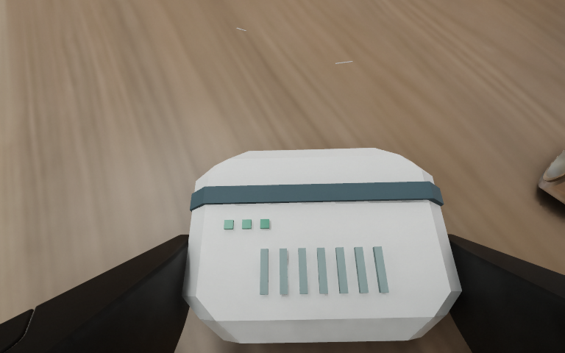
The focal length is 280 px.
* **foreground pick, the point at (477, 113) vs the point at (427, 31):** the point at (477, 113)
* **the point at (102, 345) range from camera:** 1.5 inches
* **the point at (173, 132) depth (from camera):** 5.2 inches
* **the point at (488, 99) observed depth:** 5.6 inches
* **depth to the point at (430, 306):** 2.2 inches
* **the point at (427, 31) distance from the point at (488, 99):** 2.2 inches
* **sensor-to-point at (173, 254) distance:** 2.3 inches
